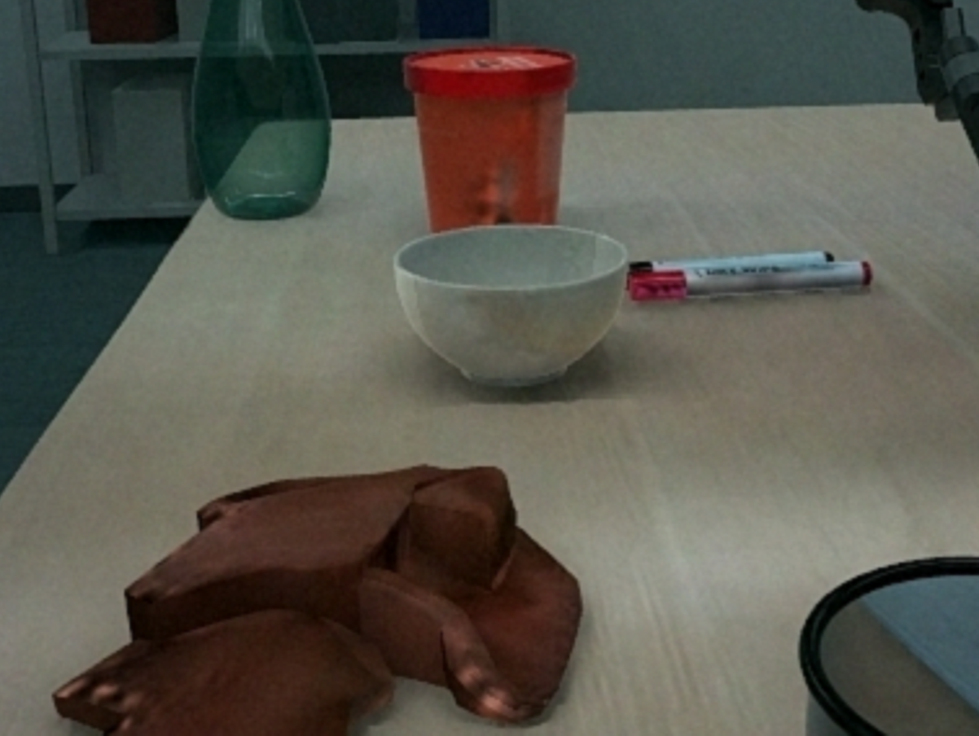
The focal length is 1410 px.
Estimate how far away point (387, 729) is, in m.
0.42
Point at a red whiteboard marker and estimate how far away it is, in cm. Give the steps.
Pixel: (747, 283)
Edges: (686, 284), (872, 274)
Size in pixels = √((872 − 686)² + (284 − 274)²) = 186 px
Actual size ≈ 11.4 cm
Depth = focal length × actual size ÷ size in pixels = 1410 × 11.4 ÷ 186 = 86.4 cm
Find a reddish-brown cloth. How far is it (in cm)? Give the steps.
Pixel: (485, 610)
Edges: (127, 619), (579, 585)
Size in pixels = √((579 − 127)² + (619 − 585)²) = 453 px
Actual size ≈ 15.2 cm
Depth = focal length × actual size ÷ size in pixels = 1410 × 15.2 ÷ 453 = 47.3 cm
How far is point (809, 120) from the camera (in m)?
1.39
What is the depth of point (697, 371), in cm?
71.5
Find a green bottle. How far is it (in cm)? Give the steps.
Pixel: (244, 123)
Edges: (194, 67), (321, 67)
Size in pixels = 321 − 194 = 127 px
Actual size ≈ 8.8 cm
Depth = focal length × actual size ÷ size in pixels = 1410 × 8.8 ÷ 127 = 97.7 cm
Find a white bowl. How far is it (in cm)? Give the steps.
Pixel: (555, 301)
Edges: (404, 305), (618, 305)
Size in pixels = 618 − 404 = 214 px
Actual size ≈ 10.3 cm
Depth = focal length × actual size ÷ size in pixels = 1410 × 10.3 ÷ 214 = 67.9 cm
